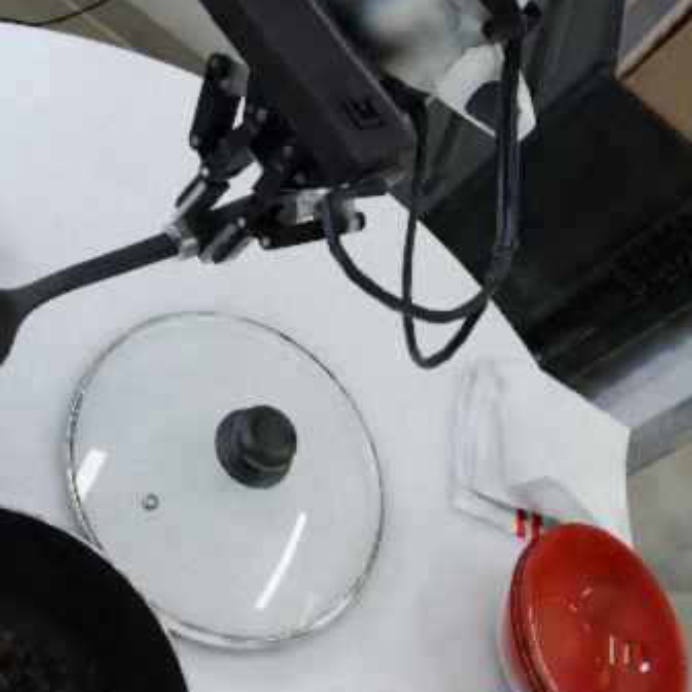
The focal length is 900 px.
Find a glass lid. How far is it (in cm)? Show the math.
Pixel: (246, 561)
Edge pixels: (105, 349), (347, 603)
Size in pixels = sqrt((347 - 105)**2 + (603 - 349)**2) = 351 px
Physical size ~ 24.3 cm
Depth = focal length * physical size / size in pixels = 900 * 24.3 / 351 = 62.3 cm
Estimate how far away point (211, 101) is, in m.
0.515
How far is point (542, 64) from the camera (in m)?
1.314
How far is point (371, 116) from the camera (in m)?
0.386
